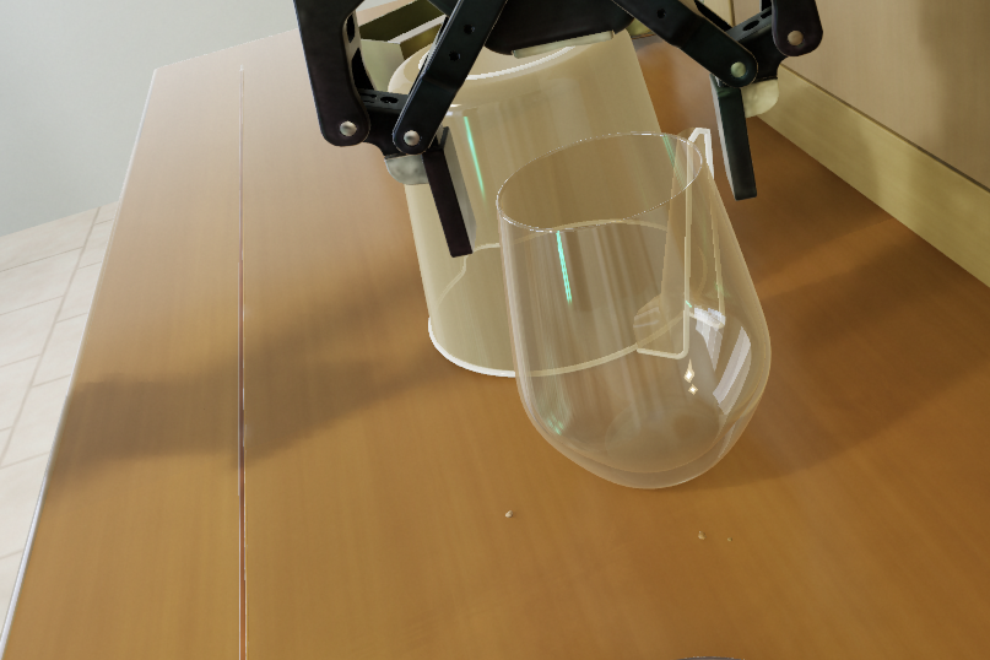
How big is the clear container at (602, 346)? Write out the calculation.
Actual size ≈ 12.0 cm
Opposite edges: (571, 143), (683, 482)
Size in the image = √((683 - 571)² + (482 - 143)²) = 357 px
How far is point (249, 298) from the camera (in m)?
0.57
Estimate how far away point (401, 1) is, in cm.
108.1
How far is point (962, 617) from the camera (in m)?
0.31
